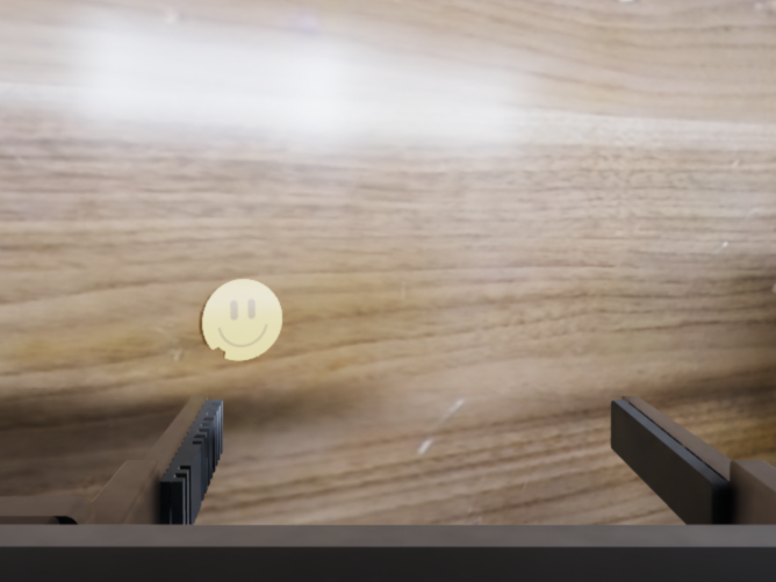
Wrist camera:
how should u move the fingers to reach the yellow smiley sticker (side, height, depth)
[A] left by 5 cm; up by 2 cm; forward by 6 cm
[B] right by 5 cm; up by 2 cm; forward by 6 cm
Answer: [A]
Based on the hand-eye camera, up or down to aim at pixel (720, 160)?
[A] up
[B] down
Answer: [A]
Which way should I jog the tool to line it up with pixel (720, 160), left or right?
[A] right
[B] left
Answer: [A]
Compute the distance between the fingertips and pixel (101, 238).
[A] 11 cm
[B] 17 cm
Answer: [A]
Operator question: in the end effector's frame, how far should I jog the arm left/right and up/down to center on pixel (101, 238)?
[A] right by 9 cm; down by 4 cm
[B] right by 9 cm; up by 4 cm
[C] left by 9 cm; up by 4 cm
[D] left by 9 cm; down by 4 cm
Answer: [C]
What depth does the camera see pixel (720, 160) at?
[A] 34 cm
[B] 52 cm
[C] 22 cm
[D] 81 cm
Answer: [A]
